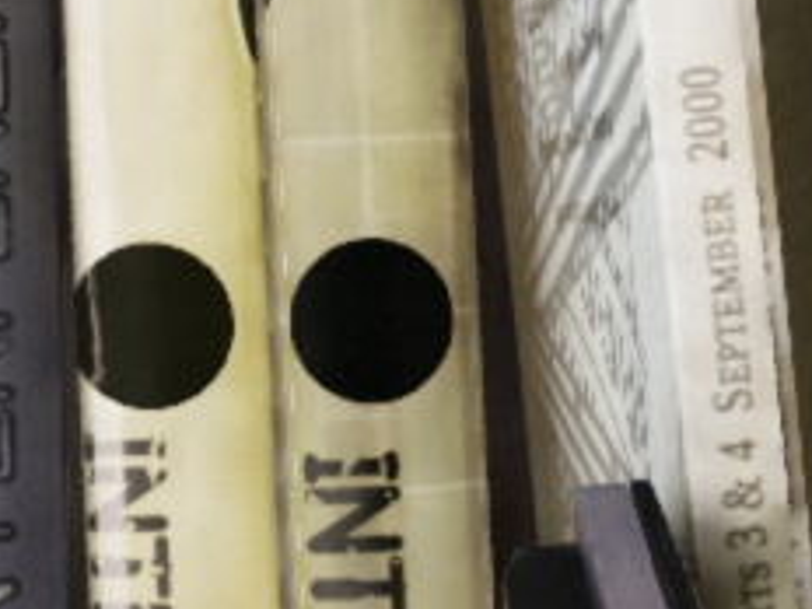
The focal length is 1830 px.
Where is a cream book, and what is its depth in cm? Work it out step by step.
Location: (383, 341)
Opposite edges: (273, 236), (475, 226)
Apparent size = √((475 − 273)² + (236 − 226)²) = 202 px
Real size ≈ 2.9 cm
Depth = focal length × real size ÷ apparent size = 1830 × 2.9 ÷ 202 = 26.3 cm
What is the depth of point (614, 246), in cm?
18.7
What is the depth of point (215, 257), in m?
0.258
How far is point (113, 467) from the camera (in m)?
0.260
